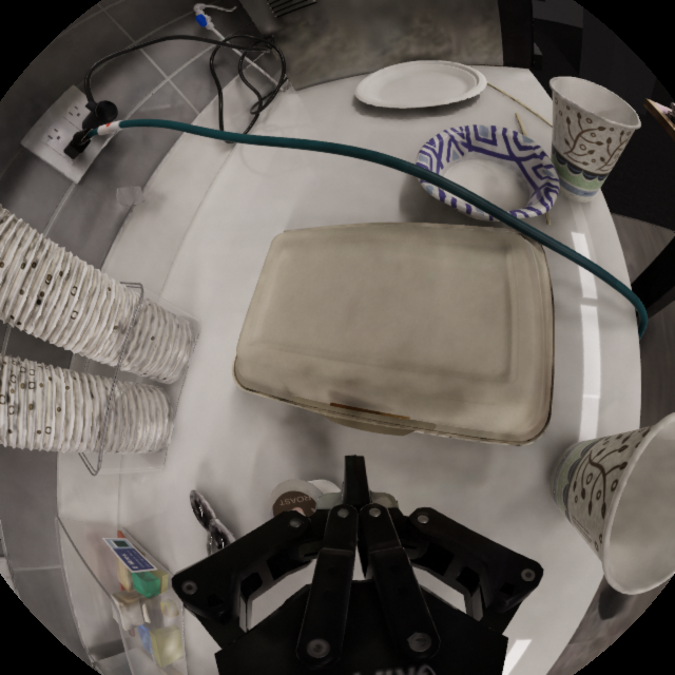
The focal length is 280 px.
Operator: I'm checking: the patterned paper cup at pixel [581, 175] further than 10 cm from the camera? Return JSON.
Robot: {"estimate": true}
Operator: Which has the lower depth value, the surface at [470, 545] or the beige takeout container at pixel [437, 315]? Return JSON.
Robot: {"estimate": "surface at [470, 545]"}
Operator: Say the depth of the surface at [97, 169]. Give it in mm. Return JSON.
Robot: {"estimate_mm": 241}
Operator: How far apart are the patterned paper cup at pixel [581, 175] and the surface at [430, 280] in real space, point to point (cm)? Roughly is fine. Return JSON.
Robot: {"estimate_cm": 22}
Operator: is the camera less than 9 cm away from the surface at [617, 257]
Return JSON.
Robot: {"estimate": false}
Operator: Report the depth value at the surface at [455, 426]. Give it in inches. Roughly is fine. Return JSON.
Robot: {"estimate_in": 6}
